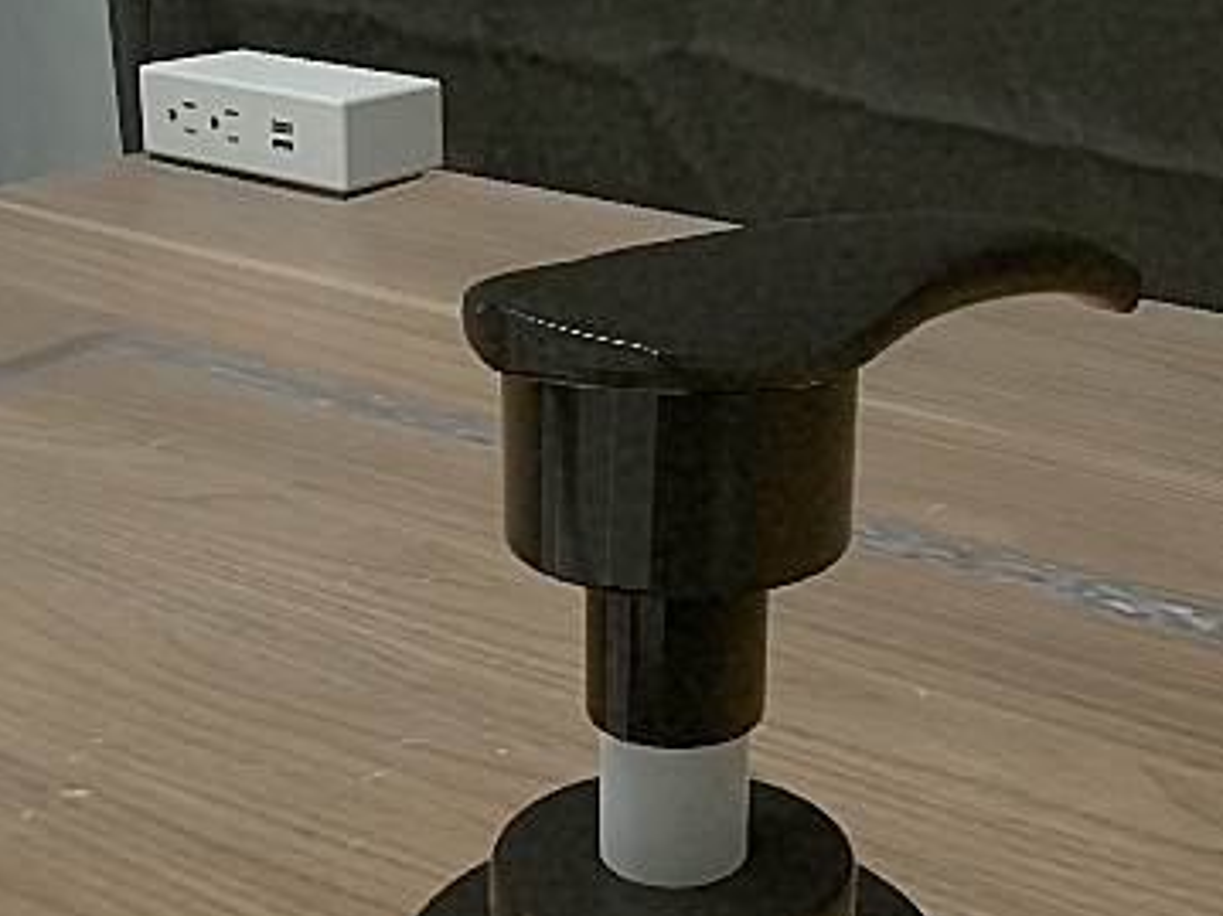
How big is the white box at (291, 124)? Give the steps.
Real size ≈ 15.5 cm
Edge pixels: (143, 101), (442, 148)
Apparent size = √((442 - 143)² + (148 - 101)²) = 303 px
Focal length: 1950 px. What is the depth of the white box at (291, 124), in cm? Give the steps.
Distance = focal length · real size / apparent size = 1950 · 15.5 / 303 = 99.8 cm
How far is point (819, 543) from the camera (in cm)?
9.3
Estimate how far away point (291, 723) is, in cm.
47.2
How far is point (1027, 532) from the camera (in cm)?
58.1
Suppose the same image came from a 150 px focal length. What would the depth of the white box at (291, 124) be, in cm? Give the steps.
Distance = focal length · real size / apparent size = 150 · 15.5 / 303 = 7.7 cm
